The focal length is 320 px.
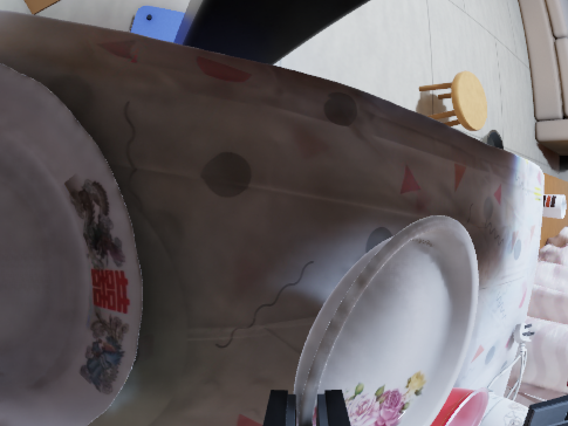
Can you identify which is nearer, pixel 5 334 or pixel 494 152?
pixel 5 334

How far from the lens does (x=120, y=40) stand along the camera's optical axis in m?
0.171

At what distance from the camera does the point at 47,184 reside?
0.131 m

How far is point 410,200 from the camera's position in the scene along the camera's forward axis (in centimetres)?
26.7

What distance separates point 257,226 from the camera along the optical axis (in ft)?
0.669

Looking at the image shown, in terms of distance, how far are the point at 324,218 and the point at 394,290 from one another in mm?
82

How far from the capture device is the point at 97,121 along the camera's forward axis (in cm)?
15.4

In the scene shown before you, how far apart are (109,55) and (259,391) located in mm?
249

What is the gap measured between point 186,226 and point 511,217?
42.1 cm

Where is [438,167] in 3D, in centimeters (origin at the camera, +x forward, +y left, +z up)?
(28.3, -14.8, 4.2)

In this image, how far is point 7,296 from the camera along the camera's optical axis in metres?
0.129

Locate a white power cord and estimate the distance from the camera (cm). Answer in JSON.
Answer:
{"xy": [519, 331], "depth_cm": 41.2}

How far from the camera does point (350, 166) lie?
233 mm

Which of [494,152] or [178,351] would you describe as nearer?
[178,351]

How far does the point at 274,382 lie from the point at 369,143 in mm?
197

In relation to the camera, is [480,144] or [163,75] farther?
[480,144]

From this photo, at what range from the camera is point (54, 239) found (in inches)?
5.55

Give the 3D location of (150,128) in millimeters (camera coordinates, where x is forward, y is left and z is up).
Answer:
(168, 76, 47)
